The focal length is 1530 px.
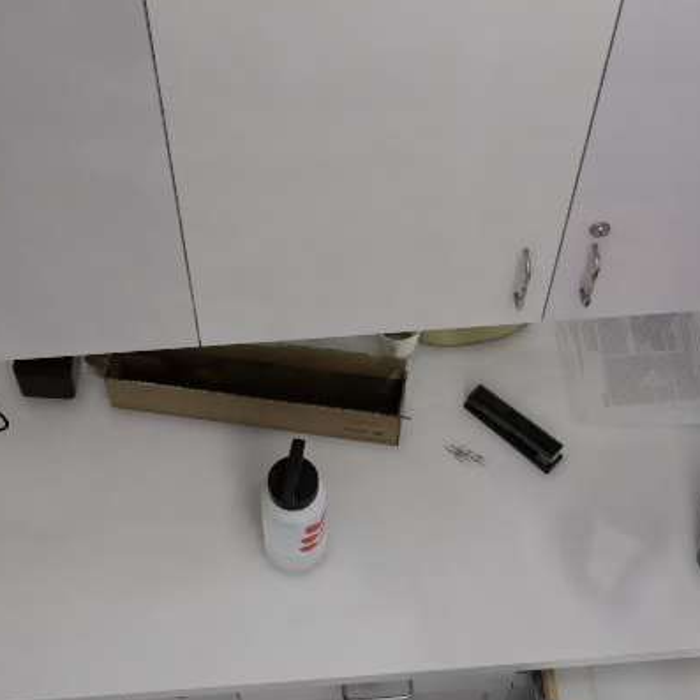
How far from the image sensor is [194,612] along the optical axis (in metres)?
2.226

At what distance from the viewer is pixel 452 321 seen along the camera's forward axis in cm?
191.4

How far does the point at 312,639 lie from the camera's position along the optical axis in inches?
87.00

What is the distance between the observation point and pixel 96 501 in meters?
2.307

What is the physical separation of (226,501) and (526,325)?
561 mm

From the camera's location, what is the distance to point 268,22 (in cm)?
138.5

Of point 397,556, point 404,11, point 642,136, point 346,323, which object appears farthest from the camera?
point 397,556

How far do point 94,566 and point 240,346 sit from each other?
394mm

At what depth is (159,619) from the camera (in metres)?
2.221

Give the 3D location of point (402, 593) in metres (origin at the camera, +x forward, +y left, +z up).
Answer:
(2.244, -0.078, -0.358)

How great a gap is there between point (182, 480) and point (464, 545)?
43.9cm

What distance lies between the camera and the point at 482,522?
2.298m

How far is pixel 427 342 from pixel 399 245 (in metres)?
0.703

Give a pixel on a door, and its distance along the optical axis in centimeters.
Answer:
[323,106], 150.2 centimeters

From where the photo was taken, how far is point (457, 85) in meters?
1.492

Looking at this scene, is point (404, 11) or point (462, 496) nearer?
point (404, 11)

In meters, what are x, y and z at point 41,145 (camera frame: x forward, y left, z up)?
(1.516, 0.307, 0.203)
